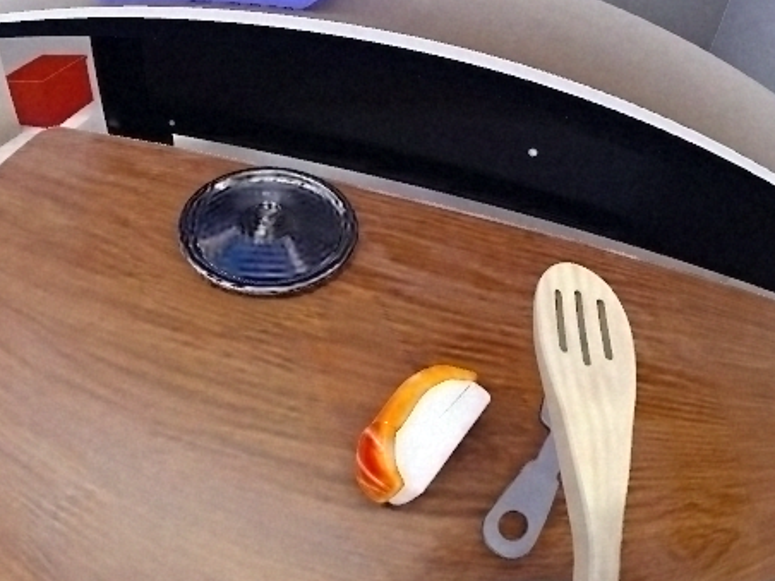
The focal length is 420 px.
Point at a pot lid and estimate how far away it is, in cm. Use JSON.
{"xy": [237, 245], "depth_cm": 21.1}
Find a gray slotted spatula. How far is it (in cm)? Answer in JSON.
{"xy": [540, 473], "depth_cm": 13.7}
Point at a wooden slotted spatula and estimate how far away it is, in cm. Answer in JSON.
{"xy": [580, 391], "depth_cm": 8.2}
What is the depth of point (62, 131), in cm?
28.0
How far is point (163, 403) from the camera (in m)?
0.15
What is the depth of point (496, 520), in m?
0.12
